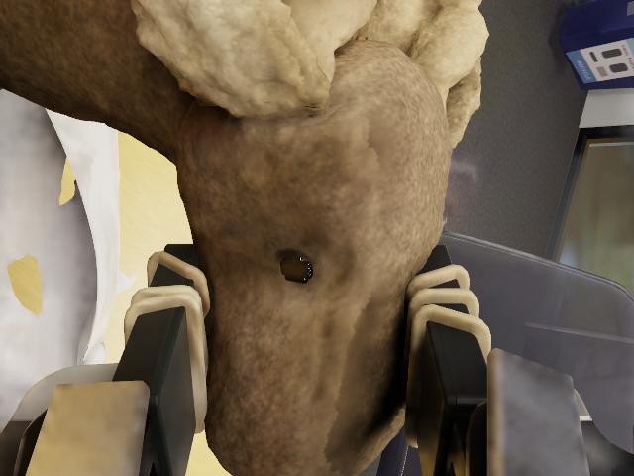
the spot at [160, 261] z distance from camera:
10 centimetres
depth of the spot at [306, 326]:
9 centimetres
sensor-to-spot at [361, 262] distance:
9 centimetres
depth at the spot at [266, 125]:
9 centimetres
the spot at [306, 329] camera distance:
9 centimetres
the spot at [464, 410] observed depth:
8 centimetres
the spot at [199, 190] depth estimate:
9 centimetres
